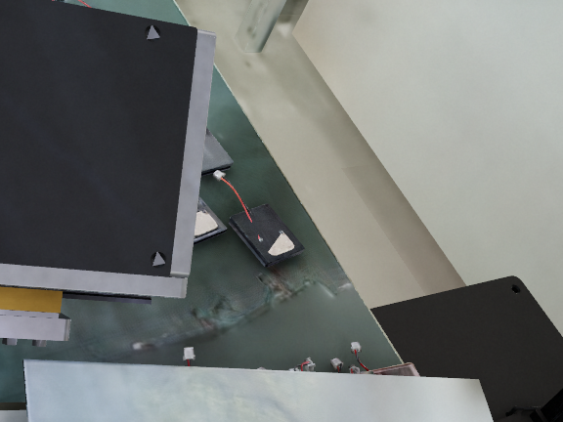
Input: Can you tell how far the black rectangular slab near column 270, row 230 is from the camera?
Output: roughly 0.508 meters
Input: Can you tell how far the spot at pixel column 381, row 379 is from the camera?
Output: roughly 0.437 meters
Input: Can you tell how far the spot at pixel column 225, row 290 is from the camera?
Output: roughly 0.478 meters
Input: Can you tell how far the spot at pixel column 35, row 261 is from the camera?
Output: roughly 0.280 meters
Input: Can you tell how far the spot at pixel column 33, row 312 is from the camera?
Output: roughly 0.284 meters
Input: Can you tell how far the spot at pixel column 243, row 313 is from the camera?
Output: roughly 0.474 meters
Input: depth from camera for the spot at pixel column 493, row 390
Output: roughly 1.107 meters
